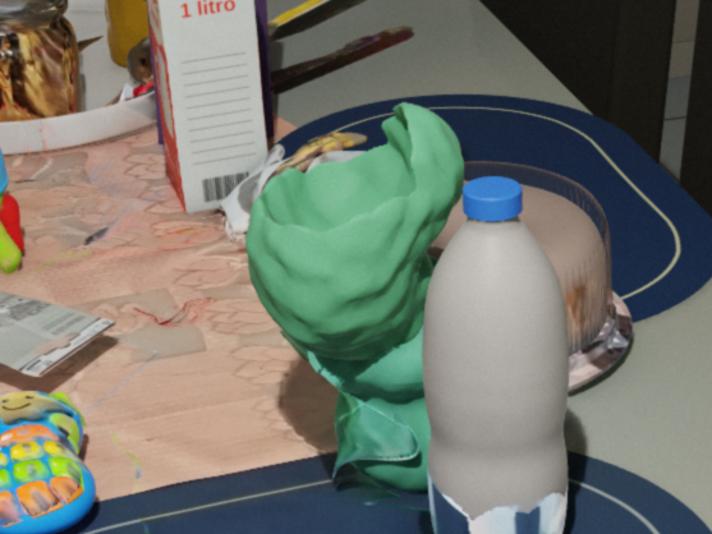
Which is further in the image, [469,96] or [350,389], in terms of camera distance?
[469,96]

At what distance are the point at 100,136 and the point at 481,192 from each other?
714 millimetres

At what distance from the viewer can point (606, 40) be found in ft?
5.942

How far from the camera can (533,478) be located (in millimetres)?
1076

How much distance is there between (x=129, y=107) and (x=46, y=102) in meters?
0.069

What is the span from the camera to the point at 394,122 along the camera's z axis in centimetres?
111.9

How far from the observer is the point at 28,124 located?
1.667 m

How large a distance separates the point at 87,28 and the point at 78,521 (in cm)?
85.6

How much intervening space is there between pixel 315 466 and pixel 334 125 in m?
0.541

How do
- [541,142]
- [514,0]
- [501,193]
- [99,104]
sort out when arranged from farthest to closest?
[514,0], [99,104], [541,142], [501,193]

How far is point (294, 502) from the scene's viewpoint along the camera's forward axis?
1.185m

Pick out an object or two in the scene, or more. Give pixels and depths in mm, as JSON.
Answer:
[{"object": "toy phone", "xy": [21, 431], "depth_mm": 1190}, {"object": "grey bottle", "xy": [474, 303], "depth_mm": 1035}, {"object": "milk carton", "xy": [225, 141], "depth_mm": 1544}, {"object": "opened grey packet", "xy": [30, 340], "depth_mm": 1324}]

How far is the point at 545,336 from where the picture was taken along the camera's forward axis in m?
1.045

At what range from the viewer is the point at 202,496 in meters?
1.195

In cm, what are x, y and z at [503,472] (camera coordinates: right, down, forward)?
(7.6, 10.6, 107.0)

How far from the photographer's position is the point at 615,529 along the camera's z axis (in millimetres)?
1145

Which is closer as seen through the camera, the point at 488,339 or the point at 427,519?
the point at 488,339

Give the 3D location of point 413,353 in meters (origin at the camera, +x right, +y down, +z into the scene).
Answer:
(0.031, 0.047, 1.128)
